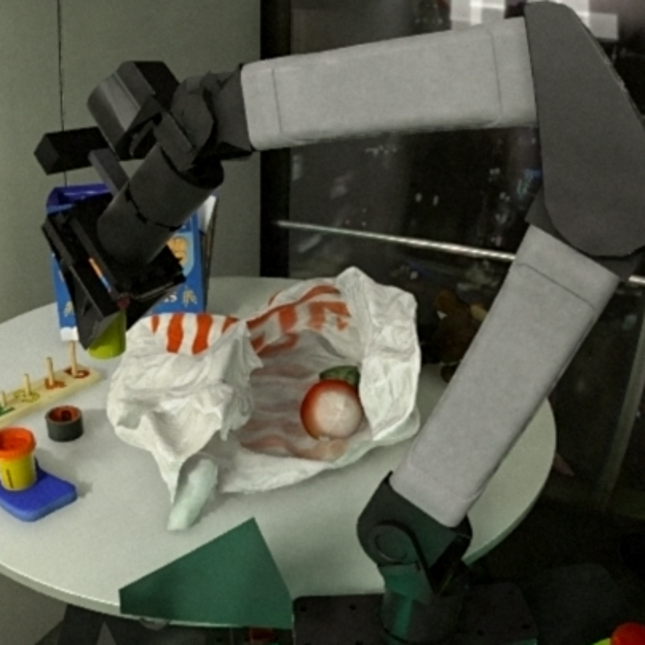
Q: Looking at this photo, is the wooden peg toy at pixel (48, 385) or the point at (557, 642) farther from where the picture was taken?
A: wooden peg toy at pixel (48, 385)
Q: What's the camera's distance to the plastic bag at pixel (195, 399) in mm? Just the number.
A: 579
Q: camera to the point at (380, 329) distance pls
In mm, please. Just the number.
A: 680
Q: Give me the range from the camera to the blue block at pixel (51, 492). In mm, please. Just the number.
A: 582
